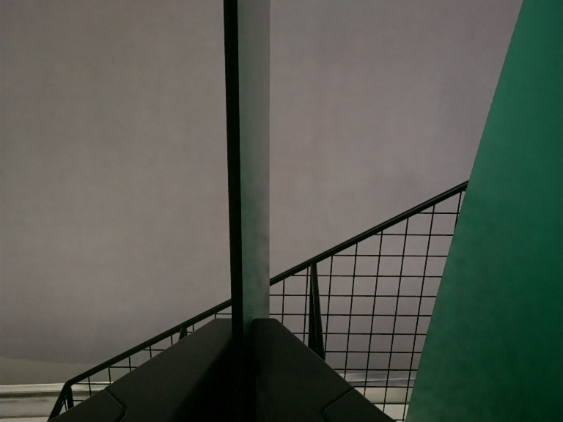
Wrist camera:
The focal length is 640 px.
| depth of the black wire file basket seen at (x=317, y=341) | 11.0 inches |
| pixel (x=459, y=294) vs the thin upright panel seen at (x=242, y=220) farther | pixel (x=459, y=294) |
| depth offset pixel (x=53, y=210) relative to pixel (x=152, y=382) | 18.0 inches |
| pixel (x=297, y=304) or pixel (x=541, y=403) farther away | pixel (x=297, y=304) |
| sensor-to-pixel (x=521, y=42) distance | 10.4 inches |
